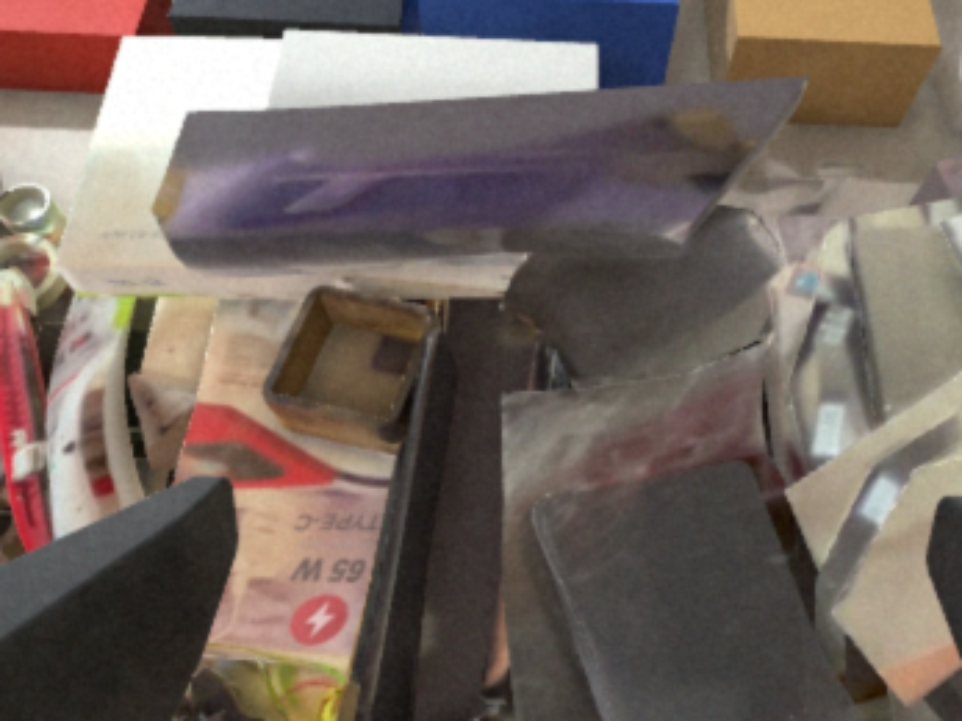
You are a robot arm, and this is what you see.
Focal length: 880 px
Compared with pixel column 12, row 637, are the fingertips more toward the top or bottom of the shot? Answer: The fingertips are nearer the top of the shot than pixel column 12, row 637.
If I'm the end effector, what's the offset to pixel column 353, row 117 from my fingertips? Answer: 7.6 centimetres to the left, 2.2 centimetres up and 24.3 centimetres forward, gripper frame.
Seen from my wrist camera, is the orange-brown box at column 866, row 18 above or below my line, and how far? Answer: Looks like 5.6 centimetres up.
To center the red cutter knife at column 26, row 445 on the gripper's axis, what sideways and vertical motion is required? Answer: To line the gripper up with the red cutter knife at column 26, row 445 in its own frame, it should move 21.4 centimetres to the left and 10.3 centimetres down.
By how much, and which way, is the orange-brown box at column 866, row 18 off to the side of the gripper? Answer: That's 15.9 centimetres to the right.
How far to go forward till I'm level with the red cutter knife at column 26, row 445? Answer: 22.5 centimetres forward.
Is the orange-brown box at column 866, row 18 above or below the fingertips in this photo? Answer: In the photo, the orange-brown box at column 866, row 18 is above the fingertips.
